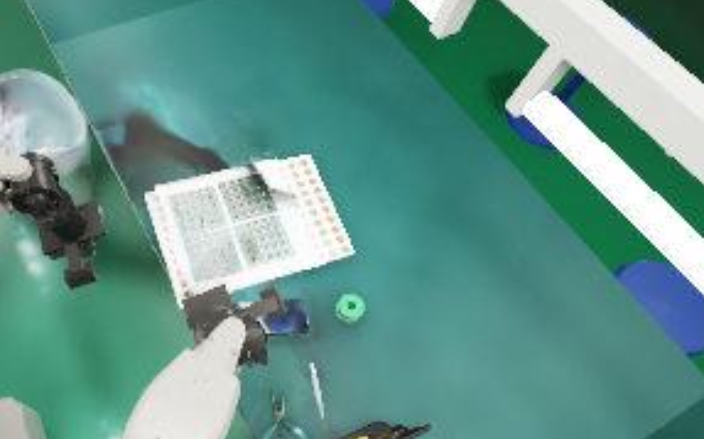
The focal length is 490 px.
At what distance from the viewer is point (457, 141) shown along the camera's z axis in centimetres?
143.4

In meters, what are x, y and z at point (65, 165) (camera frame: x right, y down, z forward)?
(-1.047, -0.197, 1.598)

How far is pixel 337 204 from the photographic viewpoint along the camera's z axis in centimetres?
122.2

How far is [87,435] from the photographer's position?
1403 mm

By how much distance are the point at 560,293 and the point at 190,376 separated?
1002mm

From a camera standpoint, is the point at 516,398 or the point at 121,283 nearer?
the point at 516,398

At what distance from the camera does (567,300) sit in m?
1.247

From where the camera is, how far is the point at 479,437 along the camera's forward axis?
1.010 m

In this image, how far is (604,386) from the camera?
1152 mm

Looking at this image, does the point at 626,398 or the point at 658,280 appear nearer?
the point at 626,398

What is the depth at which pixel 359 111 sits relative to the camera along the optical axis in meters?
1.406

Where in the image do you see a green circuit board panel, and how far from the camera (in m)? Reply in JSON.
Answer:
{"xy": [273, 246], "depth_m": 1.088}

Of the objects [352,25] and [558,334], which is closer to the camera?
[558,334]

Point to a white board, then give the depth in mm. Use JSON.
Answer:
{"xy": [320, 214], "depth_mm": 1175}

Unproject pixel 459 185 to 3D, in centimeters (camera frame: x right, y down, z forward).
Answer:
(23.9, -7.0, 135.3)

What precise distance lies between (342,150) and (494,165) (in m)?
0.397

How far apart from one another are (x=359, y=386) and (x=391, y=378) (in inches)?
2.78

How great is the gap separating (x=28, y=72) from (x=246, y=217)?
1237mm

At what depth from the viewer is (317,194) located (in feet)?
3.947
